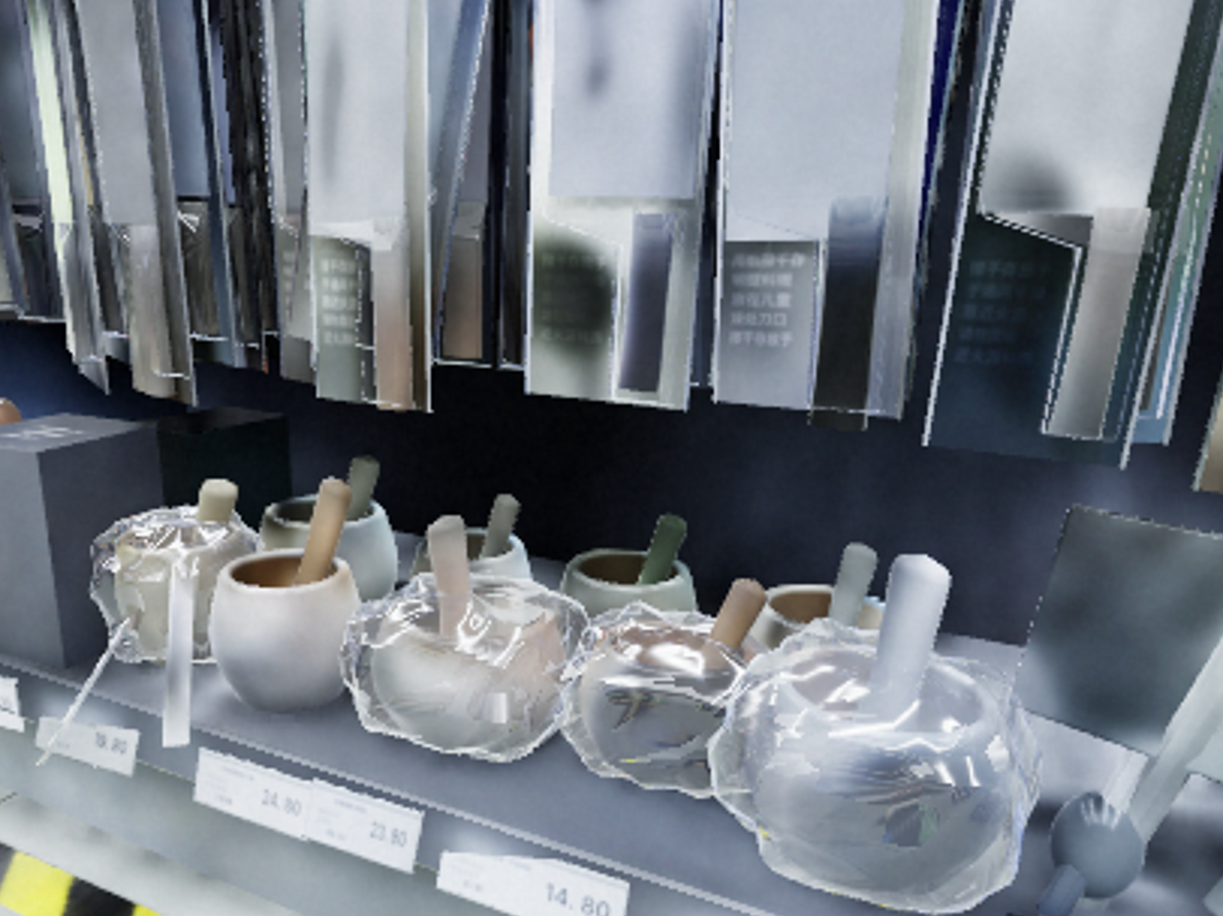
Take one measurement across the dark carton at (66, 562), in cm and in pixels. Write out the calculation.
Physical size ≈ 21.5 cm
Endpoints: (43, 416), (83, 662)
Size in pixels = √((83 − 43)² + (662 − 416)²) = 249 px
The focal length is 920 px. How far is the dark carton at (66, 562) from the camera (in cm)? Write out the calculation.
Depth = focal length × physical size ÷ size in pixels = 920 × 21.5 ÷ 249 = 79.4 cm
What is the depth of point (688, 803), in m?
0.585
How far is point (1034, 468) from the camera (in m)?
0.795
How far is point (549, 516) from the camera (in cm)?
102.1
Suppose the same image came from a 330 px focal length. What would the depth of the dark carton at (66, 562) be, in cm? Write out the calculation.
Depth = focal length × physical size ÷ size in pixels = 330 × 21.5 ÷ 249 = 28.5 cm
